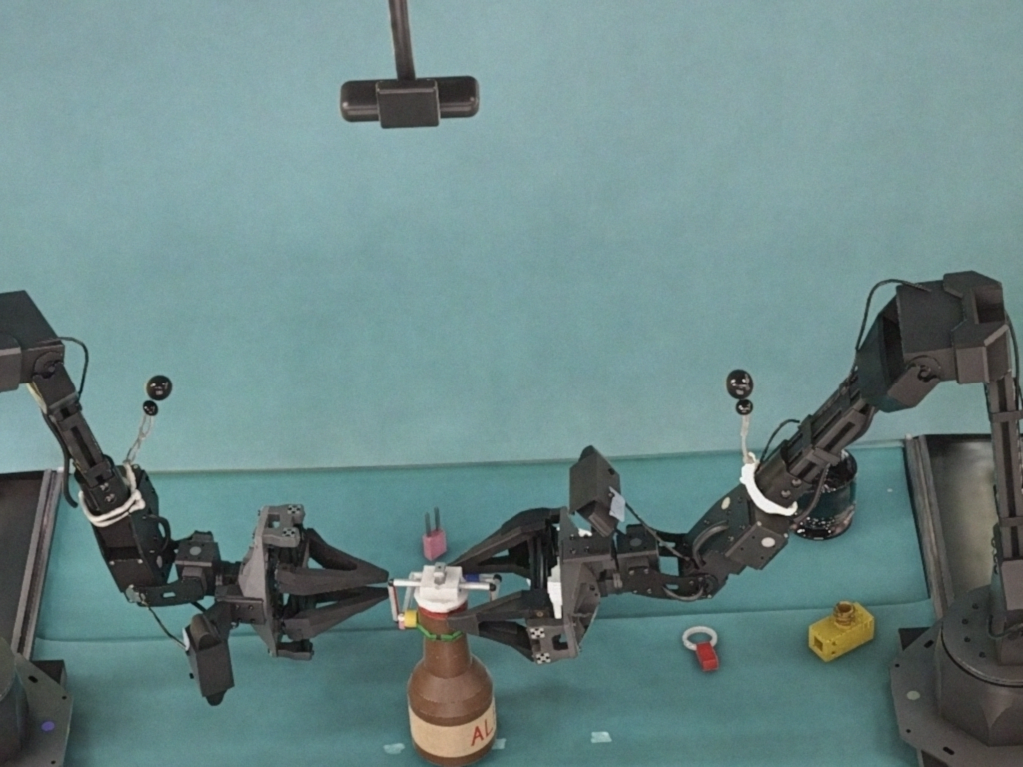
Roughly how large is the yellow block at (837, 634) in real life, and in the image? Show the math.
Physical size ≈ 6.1 cm
Edges: (816, 652), (867, 611)
Size in the image = √((867 − 816)² + (652 − 611)²) = 65 px
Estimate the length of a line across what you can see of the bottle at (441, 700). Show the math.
Physical size ≈ 7.5 cm
Edges: (408, 703), (493, 697)
Size in the image = √((493 − 408)² + (703 − 697)²) = 85 px
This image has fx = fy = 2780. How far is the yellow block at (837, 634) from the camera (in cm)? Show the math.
Distance = focal length × physical size / size in the image = 2780 × 6.1 / 65 = 260.9 cm
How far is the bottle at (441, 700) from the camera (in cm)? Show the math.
Distance = focal length × physical size / size in the image = 2780 × 7.5 / 85 = 245.3 cm
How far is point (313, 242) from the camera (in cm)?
264.3
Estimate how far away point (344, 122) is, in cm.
255.7
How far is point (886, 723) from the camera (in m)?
2.49
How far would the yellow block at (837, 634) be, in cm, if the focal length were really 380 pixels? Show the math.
Distance = focal length × physical size / size in the image = 380 × 6.1 / 65 = 35.7 cm
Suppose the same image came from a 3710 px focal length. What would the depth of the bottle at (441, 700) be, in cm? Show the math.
Distance = focal length × physical size / size in the image = 3710 × 7.5 / 85 = 327.4 cm
